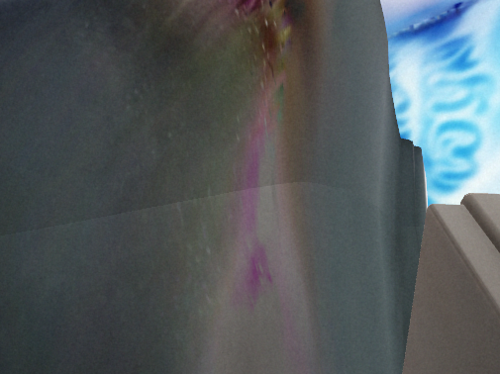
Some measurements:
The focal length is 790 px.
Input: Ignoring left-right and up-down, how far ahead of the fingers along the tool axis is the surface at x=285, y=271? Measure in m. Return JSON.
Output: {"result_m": 0.060}
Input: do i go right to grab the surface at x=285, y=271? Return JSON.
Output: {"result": true}
